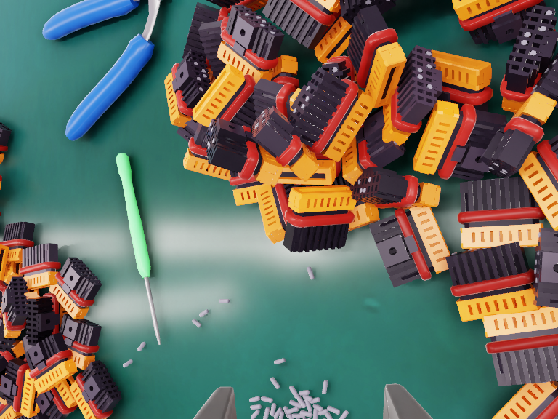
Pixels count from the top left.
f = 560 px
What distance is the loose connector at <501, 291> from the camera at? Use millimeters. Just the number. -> 246
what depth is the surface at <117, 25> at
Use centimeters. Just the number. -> 40.9
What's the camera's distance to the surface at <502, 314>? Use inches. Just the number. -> 9.7
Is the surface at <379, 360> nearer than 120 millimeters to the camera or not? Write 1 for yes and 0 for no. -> 0
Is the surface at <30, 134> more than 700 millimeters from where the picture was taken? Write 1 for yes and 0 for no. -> 0
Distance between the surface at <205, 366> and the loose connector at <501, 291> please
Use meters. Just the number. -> 0.184
